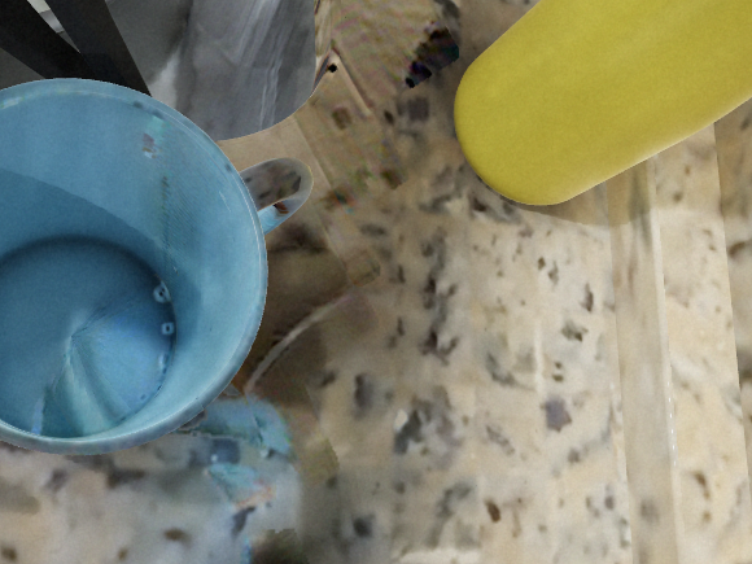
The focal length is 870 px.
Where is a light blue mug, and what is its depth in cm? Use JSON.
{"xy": [58, 227], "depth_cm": 24.2}
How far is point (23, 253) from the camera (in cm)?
24.4
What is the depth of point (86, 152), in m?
0.21
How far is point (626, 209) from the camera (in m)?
0.31
